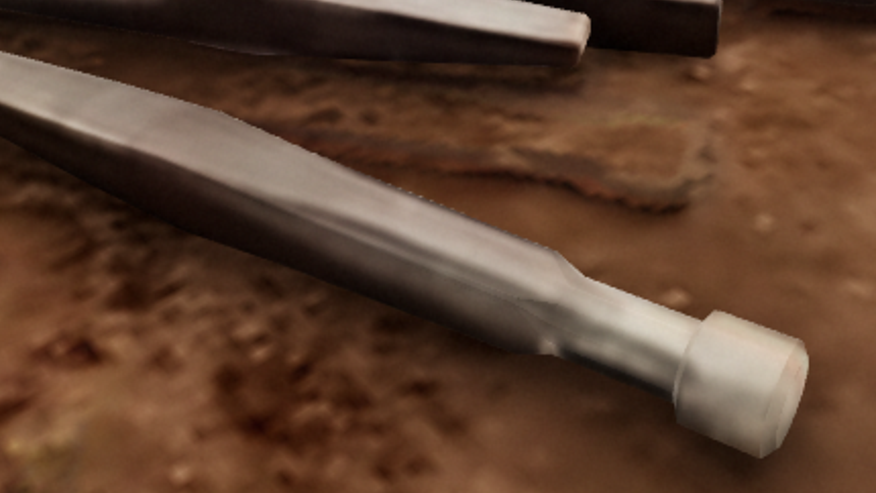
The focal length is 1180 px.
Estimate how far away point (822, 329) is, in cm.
20.5
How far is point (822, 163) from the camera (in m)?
0.24
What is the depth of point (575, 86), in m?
0.27
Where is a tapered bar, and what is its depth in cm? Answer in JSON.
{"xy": [41, 113], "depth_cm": 24.5}
